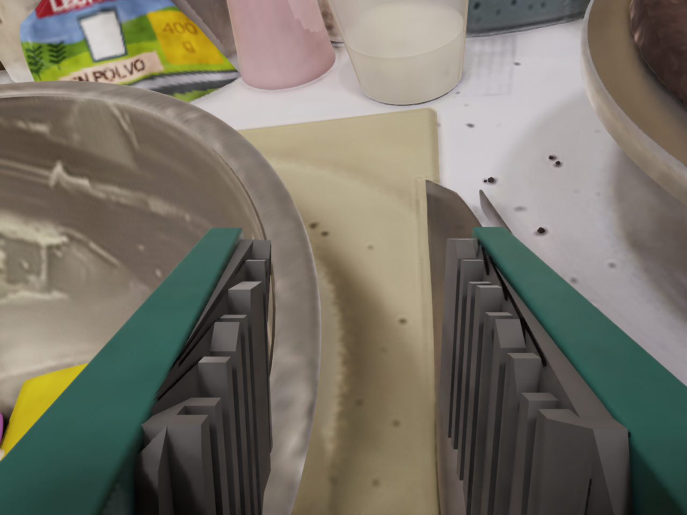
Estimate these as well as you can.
Nearer to camera: the surface at column 674, row 336, or the surface at column 61, row 76? The surface at column 674, row 336
Nearer to camera: the surface at column 360, row 414, or the surface at column 655, row 8? The surface at column 655, row 8
Nearer to camera: the surface at column 42, row 101, or the surface at column 262, row 365? The surface at column 262, row 365
How much distance separates the camera from the surface at column 616, row 108? 8.4 inches
Could you tell me how far apart the surface at column 655, row 8 and the surface at column 616, row 108 really are? 2.0 inches
